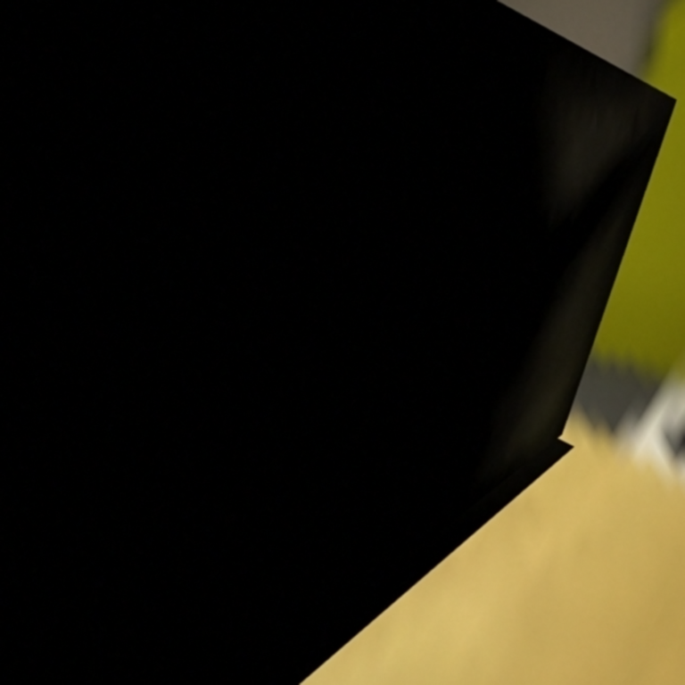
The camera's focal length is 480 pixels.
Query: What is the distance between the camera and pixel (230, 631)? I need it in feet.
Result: 6.5
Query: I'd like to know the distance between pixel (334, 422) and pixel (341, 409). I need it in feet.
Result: 0.2
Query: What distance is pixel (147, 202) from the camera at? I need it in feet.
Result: 3.8
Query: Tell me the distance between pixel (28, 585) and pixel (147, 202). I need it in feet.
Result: 3.5
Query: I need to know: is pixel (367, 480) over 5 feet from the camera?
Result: yep
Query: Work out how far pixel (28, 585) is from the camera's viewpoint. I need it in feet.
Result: 4.2
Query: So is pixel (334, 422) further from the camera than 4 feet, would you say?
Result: yep
